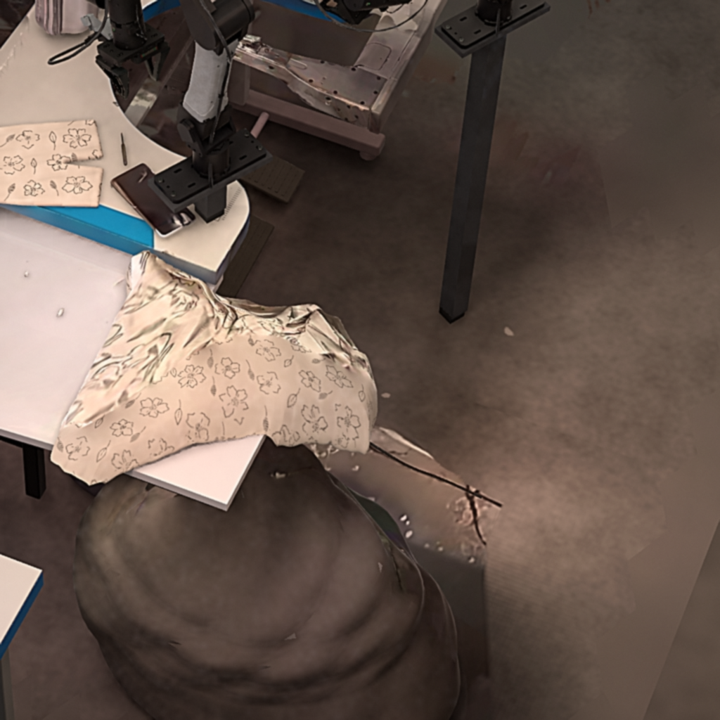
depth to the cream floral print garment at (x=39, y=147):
15.5 feet
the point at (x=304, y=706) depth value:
15.5 feet
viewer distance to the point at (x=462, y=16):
15.8 feet
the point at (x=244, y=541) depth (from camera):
15.4 feet
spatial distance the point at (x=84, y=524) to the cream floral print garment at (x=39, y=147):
2.3 feet
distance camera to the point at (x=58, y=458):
14.4 feet
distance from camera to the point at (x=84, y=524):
15.9 feet
